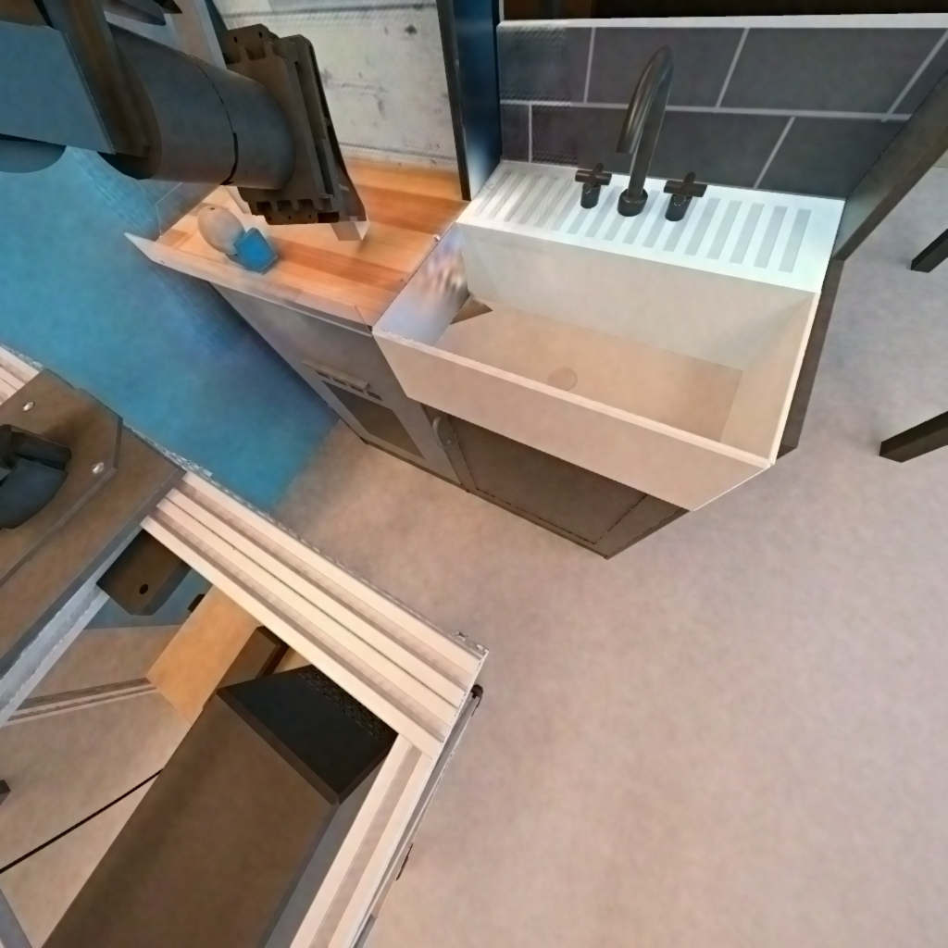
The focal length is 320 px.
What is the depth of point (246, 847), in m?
0.259
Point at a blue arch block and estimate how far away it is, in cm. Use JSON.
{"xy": [255, 243], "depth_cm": 35.5}
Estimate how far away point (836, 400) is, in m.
0.763
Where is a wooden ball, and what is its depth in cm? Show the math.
Location: (208, 222)
Endpoints: (212, 247), (226, 209)
Apparent span = √((226 − 212)² + (247 − 209)²) = 40 px
True span ≈ 4.1 cm
Depth = focal length × true span / apparent span = 320 × 4.1 / 40 = 32.8 cm
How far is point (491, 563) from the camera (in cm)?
73.7
